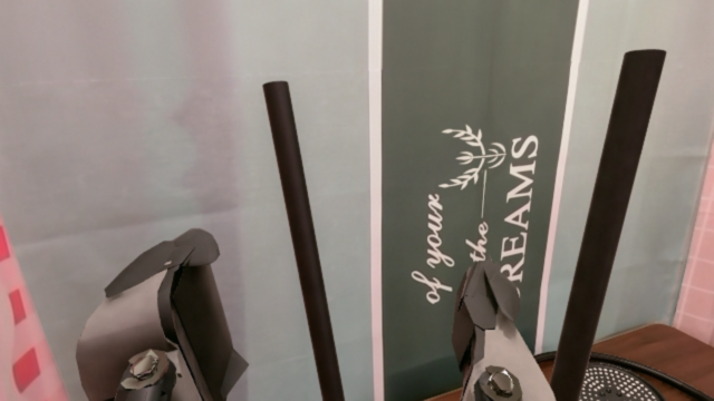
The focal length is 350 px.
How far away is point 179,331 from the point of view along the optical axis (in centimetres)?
8.5

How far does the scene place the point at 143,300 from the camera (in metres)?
0.08

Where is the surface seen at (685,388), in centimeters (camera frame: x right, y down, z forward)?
(50.6, 29.0, 54.3)

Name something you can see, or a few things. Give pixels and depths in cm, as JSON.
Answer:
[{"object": "black shower hose", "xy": [682, 387], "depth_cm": 54.6}, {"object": "stool", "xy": [598, 258], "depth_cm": 25.3}]

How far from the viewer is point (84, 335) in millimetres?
75

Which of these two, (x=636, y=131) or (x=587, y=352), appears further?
(x=587, y=352)

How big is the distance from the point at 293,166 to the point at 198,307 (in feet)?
0.71

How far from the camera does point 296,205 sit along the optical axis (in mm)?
309

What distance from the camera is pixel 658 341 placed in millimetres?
666

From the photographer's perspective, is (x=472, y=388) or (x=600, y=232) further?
(x=600, y=232)

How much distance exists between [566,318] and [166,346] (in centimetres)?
29.1

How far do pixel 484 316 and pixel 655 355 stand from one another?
763 millimetres

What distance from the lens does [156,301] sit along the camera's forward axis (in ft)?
0.27

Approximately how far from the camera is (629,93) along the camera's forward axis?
0.23 m

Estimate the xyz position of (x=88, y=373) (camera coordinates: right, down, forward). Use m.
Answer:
(-0.058, 0.038, 0.077)

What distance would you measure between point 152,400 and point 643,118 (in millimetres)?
292

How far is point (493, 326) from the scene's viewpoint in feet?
0.32

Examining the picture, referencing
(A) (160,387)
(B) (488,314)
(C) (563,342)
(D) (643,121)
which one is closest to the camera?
(A) (160,387)
